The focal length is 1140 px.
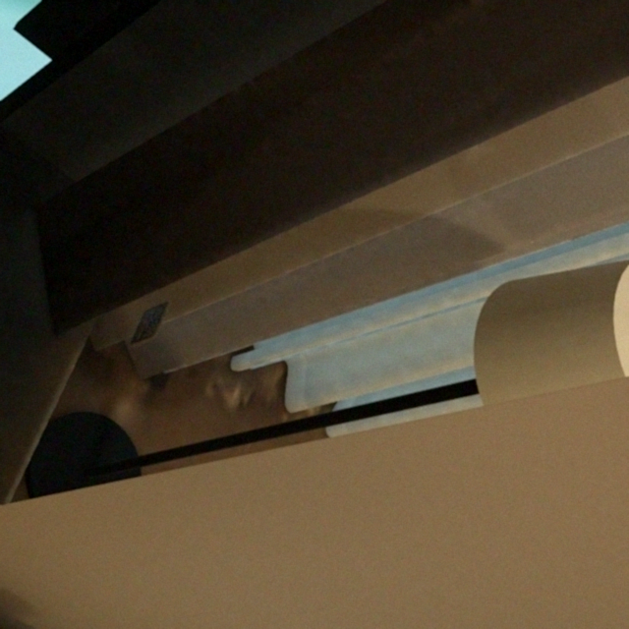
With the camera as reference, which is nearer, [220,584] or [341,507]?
[341,507]

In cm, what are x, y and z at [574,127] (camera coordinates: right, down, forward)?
(36.2, -26.1, 158.4)

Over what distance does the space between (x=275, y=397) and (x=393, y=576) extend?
1.82m

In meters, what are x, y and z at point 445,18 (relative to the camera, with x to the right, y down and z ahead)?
(0.181, -0.410, 1.573)

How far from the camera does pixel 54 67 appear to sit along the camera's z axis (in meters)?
2.33

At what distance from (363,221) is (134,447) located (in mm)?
928

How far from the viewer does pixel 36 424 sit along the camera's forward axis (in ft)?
7.69

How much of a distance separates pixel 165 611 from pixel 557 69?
2.788 ft

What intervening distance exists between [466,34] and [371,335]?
1180mm

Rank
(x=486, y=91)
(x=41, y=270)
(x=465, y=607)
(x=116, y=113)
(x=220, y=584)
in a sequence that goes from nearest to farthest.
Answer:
(x=465, y=607), (x=220, y=584), (x=486, y=91), (x=116, y=113), (x=41, y=270)

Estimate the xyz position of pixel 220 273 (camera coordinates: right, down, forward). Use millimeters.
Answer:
(-179, -78, 2175)

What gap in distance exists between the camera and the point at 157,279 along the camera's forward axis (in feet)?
7.00

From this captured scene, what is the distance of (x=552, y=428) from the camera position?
73.7cm

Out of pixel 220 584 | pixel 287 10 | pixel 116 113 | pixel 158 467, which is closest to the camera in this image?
pixel 220 584

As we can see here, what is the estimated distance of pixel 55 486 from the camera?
239.6 cm

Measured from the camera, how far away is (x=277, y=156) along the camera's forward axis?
6.094 ft

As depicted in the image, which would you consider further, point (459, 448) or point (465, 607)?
point (465, 607)

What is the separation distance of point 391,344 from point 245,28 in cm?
89.7

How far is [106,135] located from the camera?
2.35 m

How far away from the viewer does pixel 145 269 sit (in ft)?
7.07

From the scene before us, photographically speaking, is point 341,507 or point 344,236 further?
point 344,236

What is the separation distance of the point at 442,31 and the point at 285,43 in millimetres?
460

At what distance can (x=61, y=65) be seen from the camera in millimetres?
2292
